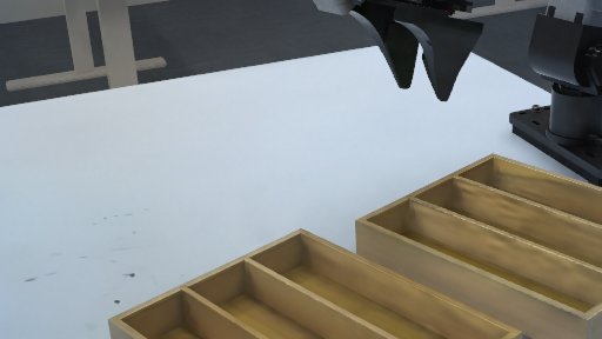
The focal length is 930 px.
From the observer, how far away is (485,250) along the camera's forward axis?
871 mm

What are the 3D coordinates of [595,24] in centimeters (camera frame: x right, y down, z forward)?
(31.4, -15.5, 99.6)

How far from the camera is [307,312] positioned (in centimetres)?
78.1

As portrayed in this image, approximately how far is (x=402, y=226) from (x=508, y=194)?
108mm

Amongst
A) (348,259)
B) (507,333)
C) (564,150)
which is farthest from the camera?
(564,150)

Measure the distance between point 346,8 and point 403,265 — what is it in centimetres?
23.8

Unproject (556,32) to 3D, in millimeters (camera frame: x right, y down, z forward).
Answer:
(278, -149, 1015)

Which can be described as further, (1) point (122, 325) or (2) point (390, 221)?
(2) point (390, 221)

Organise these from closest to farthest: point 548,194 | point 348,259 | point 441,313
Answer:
point 441,313
point 348,259
point 548,194

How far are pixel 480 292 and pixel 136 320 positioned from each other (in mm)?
289

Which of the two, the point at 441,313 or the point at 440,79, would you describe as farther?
the point at 440,79

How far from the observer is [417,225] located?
92.9cm

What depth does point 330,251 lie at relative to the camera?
846 millimetres

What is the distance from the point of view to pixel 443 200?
0.966m

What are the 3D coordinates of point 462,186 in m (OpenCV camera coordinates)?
(0.166, 0.018, 0.960)

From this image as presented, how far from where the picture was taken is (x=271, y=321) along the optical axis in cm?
80.1

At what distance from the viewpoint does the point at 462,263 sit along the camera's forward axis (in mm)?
805

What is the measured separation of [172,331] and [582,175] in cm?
50.4

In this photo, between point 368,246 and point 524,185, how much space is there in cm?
20.6

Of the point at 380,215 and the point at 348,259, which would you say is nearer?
the point at 348,259

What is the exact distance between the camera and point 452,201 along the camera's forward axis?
976 mm

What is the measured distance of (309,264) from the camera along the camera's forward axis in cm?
87.8

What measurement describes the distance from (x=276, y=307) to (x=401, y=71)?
27.7cm
